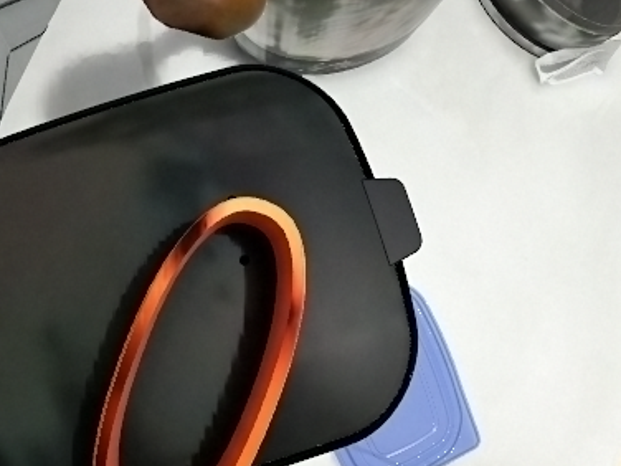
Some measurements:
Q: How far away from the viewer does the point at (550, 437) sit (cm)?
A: around 48cm
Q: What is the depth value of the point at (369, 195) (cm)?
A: around 21cm
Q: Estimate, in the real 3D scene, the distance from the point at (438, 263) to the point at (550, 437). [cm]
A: around 19cm
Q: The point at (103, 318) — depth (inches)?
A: around 7in
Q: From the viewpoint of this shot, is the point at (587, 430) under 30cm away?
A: no
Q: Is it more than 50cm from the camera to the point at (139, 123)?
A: no
